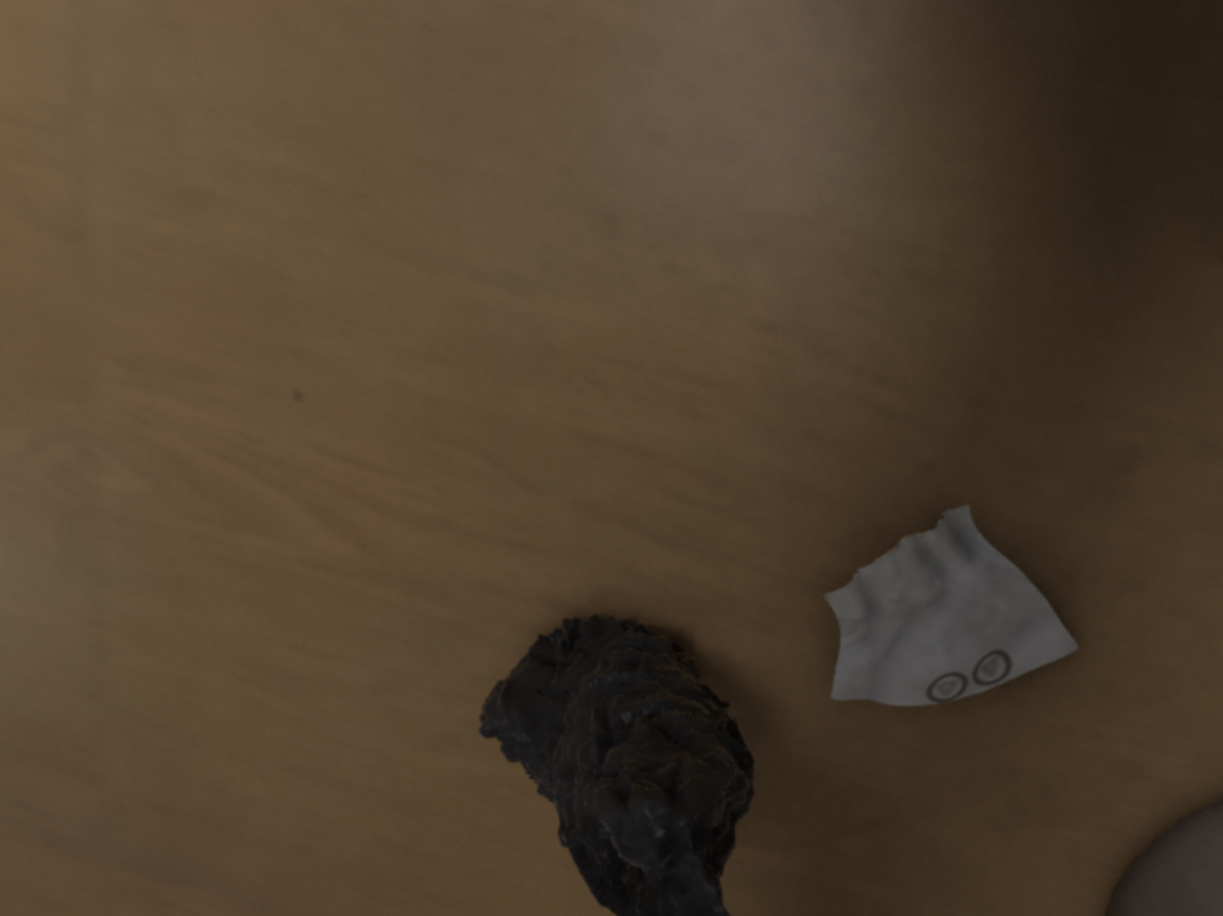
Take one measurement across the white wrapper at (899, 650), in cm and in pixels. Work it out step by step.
Physical size ≈ 9.2 cm
Edge pixels: (831, 693), (1023, 573)
Size in pixels = sqrt((1023 - 831)^2 + (693 - 573)^2) = 226 px
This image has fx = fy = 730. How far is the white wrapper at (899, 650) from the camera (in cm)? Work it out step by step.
Distance from the camera = focal length * physical size / size in pixels = 730 * 9.2 / 226 = 29.7 cm
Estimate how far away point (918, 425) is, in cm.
31.6
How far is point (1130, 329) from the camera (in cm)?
29.1
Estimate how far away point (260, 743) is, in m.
0.438
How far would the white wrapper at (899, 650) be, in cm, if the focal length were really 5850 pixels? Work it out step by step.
Distance from the camera = focal length * physical size / size in pixels = 5850 * 9.2 / 226 = 238.1 cm
